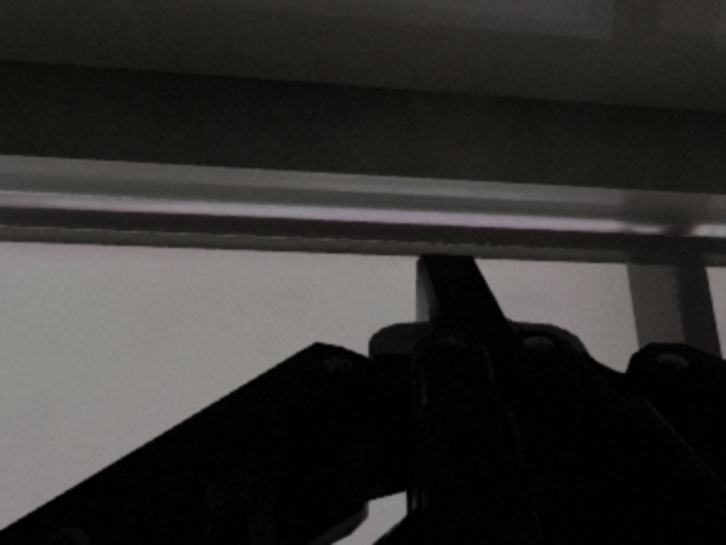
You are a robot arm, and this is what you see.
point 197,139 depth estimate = 79 cm
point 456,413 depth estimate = 10 cm
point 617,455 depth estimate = 10 cm
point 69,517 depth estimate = 9 cm
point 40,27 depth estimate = 73 cm
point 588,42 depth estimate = 80 cm
